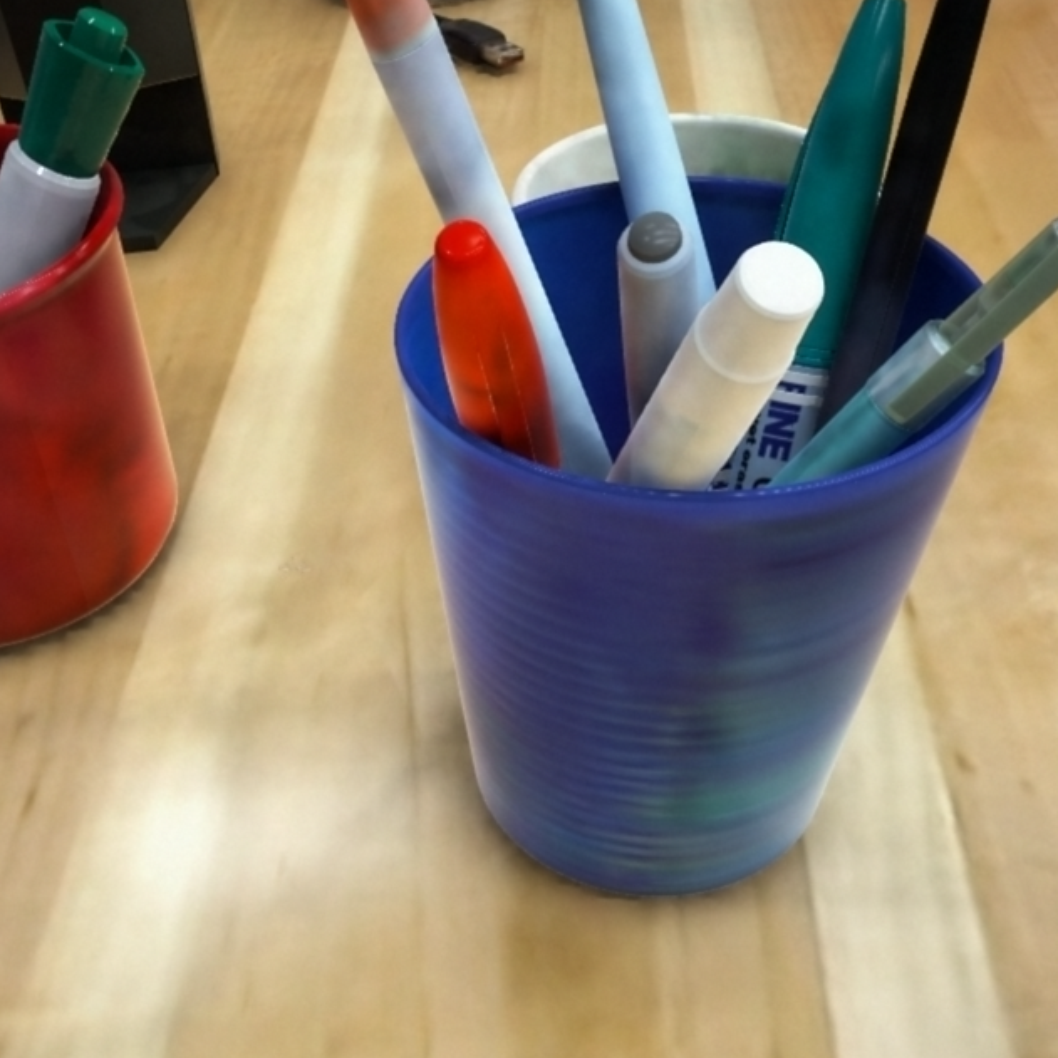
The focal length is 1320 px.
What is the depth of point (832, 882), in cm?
22.4
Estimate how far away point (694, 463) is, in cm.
14.7
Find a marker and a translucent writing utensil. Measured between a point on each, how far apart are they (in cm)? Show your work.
Marker: at (763, 305), depth ≈ 12.3 cm
Translucent writing utensil: at (835, 450), depth ≈ 17.3 cm
Difference in the image plane ≈ 2.4 cm
Depth difference = 17.3 - 12.3 = 5.0 cm
Straight-line distance = sqrt(difference in the image plane^2 + depth difference^2) = sqrt(2.4^2 + 5.0^2) = 5.5 cm
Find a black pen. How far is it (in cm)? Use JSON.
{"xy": [917, 140], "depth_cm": 18.0}
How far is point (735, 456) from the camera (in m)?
0.20
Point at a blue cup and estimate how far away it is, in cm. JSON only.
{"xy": [612, 726], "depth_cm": 18.8}
